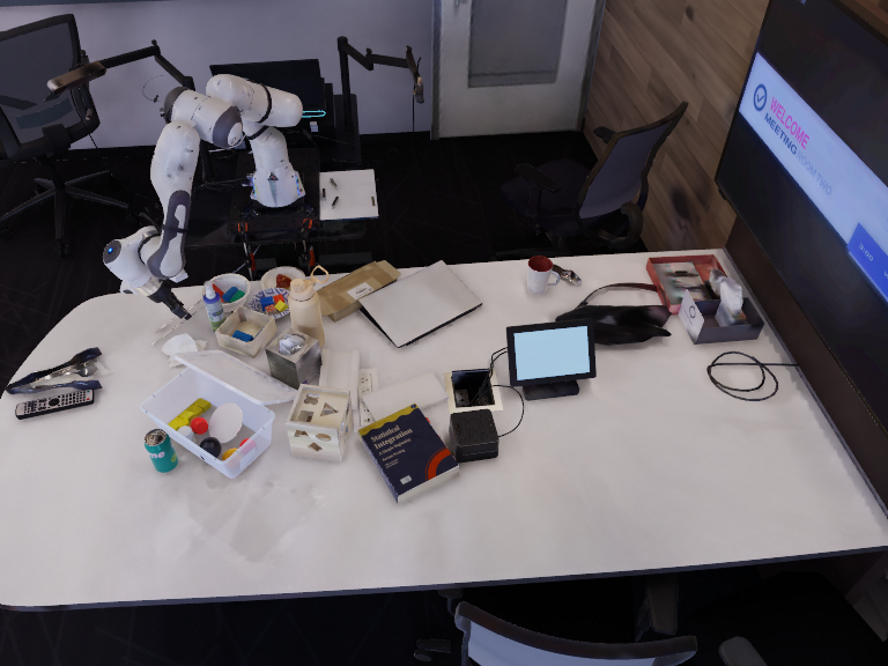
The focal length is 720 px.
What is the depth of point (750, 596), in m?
1.976
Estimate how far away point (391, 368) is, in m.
2.197
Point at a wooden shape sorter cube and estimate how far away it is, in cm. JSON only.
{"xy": [313, 431], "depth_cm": 187.1}
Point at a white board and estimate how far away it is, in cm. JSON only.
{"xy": [349, 189], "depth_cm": 259.7}
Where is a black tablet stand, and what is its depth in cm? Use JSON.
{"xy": [570, 353], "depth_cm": 209.3}
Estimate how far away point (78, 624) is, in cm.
237.4
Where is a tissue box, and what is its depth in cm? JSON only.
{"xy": [289, 357], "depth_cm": 204.1}
